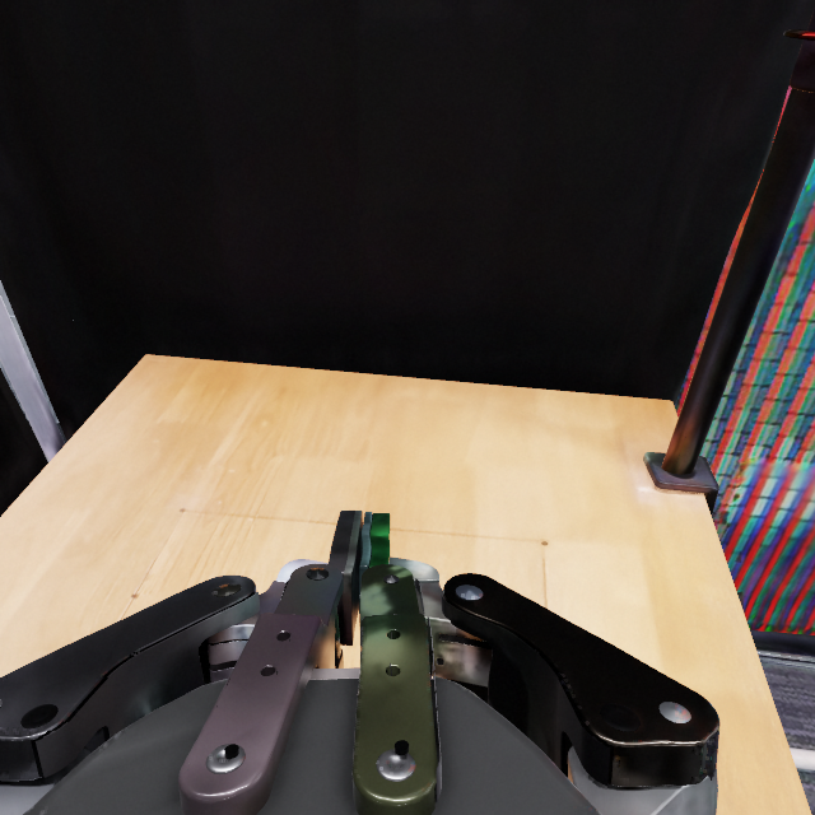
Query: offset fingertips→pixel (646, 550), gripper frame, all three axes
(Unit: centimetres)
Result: Measured from the fingertips in the gripper frame, pixel (646, 550) lies 20.5cm right, 15.2cm down and 28.2cm forward.
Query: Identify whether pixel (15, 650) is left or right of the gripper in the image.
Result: With the gripper as reference, pixel (15, 650) sits to the left.
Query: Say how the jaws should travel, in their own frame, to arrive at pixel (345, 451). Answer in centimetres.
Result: In gripper coordinates, the offset from the fingertips to pixel (345, 451) is 4.6cm left, 10.4cm down and 39.0cm forward.
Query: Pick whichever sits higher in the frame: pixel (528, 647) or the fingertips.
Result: The fingertips are higher in the frame.
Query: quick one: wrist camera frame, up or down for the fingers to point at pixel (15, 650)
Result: For pointing at pixel (15, 650), the required shift in the wrist image is down.
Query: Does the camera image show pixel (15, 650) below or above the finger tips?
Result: Pixel (15, 650) appears below the finger tips in the camera image.
